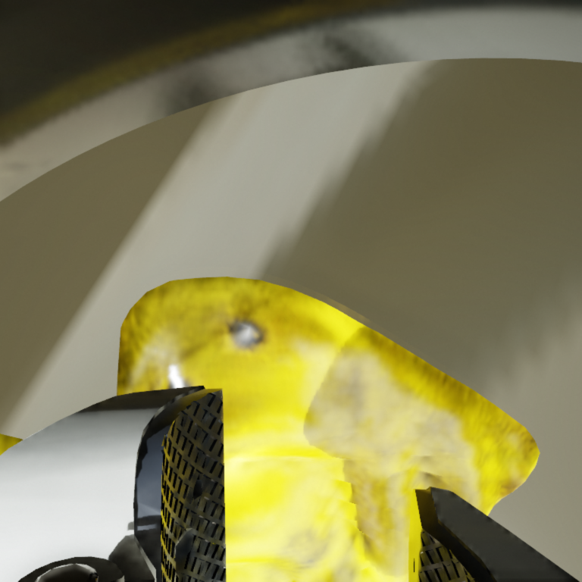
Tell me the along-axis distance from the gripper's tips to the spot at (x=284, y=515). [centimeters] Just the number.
2
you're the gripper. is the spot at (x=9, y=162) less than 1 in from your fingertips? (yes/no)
no
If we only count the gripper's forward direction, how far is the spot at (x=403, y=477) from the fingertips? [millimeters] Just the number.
22
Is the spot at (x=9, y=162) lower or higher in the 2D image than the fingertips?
higher
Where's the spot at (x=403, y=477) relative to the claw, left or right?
right
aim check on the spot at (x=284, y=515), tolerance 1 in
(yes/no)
yes
